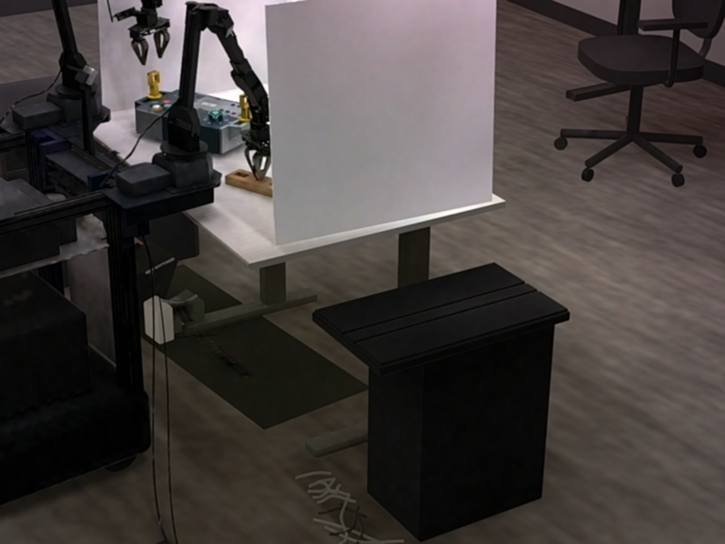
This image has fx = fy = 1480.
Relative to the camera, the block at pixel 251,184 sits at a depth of 4.0 metres.
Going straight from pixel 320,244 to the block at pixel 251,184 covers 0.4 metres.
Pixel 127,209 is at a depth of 3.7 metres.
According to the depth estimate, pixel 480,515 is 3.9 metres from the camera.
